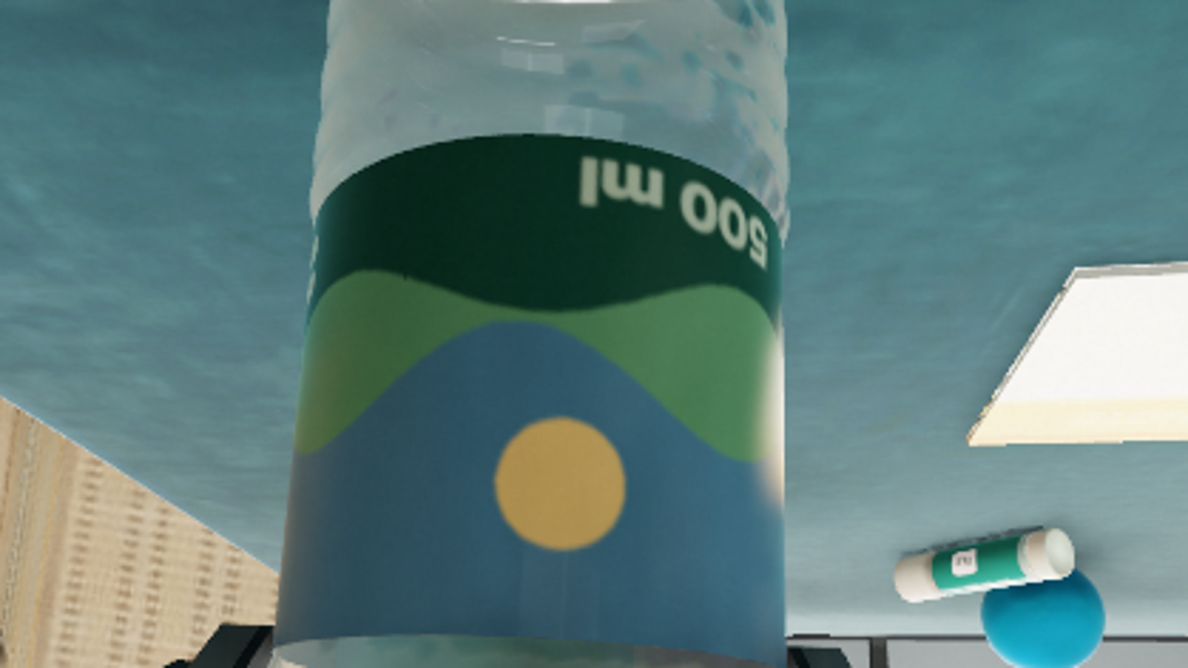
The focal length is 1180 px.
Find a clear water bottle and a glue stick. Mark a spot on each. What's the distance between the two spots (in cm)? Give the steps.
Clear water bottle: at (518, 658), depth: about 11.8 cm
Glue stick: at (1053, 558), depth: about 58.2 cm
Gap in the image plane: about 25.6 cm
Depth gap = 58.2 - 11.8 = 46.4 cm
Straight-line distance = sqrt(gap in the image plane^2 + depth gap^2) = sqrt(25.6^2 + 46.4^2) = 53.0 cm
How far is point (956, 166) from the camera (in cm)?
26.2
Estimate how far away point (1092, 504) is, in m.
0.546
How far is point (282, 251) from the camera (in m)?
0.309
